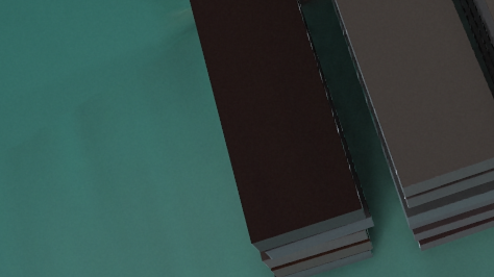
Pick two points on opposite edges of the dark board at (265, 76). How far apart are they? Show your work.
True size ~ 8.1 cm
Edge pixels: (213, 93), (316, 60)
Apparent size = sqrt((316 - 213)**2 + (93 - 60)**2) = 108 px
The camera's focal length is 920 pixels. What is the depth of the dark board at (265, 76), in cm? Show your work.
Distance = focal length * true size / apparent size = 920 * 8.1 / 108 = 69.0 cm
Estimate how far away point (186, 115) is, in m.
0.843
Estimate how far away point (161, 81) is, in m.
0.861
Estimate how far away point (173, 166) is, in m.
0.824
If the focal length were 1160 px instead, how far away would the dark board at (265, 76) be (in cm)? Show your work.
Distance = focal length * true size / apparent size = 1160 * 8.1 / 108 = 87.0 cm
